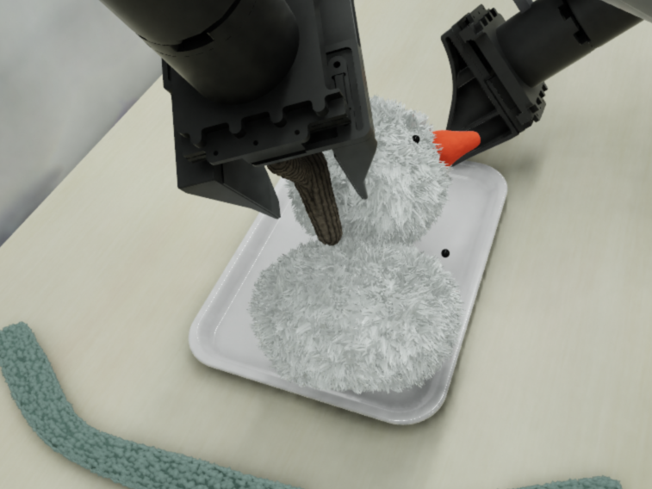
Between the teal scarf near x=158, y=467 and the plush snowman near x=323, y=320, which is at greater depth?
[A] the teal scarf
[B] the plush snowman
[A] the teal scarf
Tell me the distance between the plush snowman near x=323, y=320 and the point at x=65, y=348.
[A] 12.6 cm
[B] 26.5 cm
[B] 26.5 cm
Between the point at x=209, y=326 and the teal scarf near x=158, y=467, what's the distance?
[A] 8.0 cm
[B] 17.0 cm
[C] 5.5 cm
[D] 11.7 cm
[D] 11.7 cm
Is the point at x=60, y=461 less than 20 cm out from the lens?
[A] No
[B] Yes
[A] No
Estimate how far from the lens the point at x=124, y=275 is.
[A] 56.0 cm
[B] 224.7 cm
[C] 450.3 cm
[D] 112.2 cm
[A] 56.0 cm
